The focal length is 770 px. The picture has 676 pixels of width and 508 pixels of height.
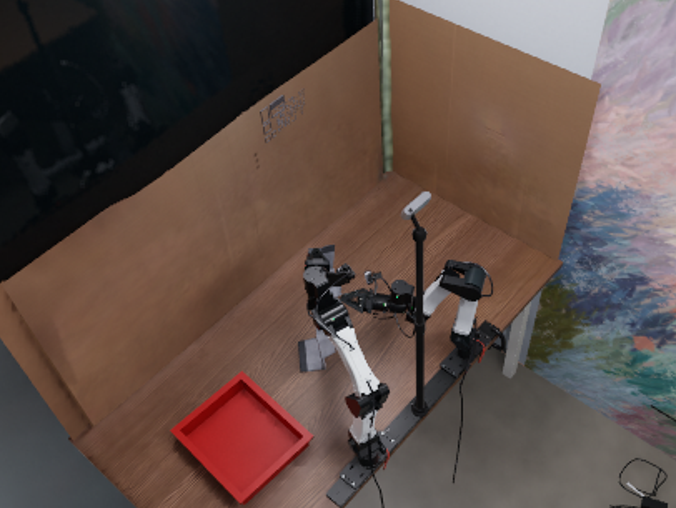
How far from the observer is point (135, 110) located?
6.860 ft

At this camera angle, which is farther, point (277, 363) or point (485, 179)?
point (485, 179)

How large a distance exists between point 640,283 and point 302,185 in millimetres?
1209

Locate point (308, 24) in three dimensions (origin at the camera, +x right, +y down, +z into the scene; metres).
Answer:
(-0.093, -0.729, 2.475)

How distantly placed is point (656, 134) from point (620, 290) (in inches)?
27.15

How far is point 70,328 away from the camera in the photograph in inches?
86.92

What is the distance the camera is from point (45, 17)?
5.756 ft

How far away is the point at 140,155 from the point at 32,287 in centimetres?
47.0

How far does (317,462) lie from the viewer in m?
2.378

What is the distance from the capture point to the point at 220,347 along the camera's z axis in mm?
2679

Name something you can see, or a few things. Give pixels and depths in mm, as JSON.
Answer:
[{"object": "red container", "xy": [257, 428], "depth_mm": 2459}]

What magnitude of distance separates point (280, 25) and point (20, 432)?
1.479 meters

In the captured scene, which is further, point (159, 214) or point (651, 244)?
point (651, 244)

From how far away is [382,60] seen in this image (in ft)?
9.132

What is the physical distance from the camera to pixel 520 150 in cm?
262.0

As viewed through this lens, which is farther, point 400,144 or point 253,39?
point 400,144

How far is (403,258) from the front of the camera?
2.887 metres

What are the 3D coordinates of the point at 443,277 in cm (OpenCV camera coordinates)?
(31.0, 6.9, 227.7)
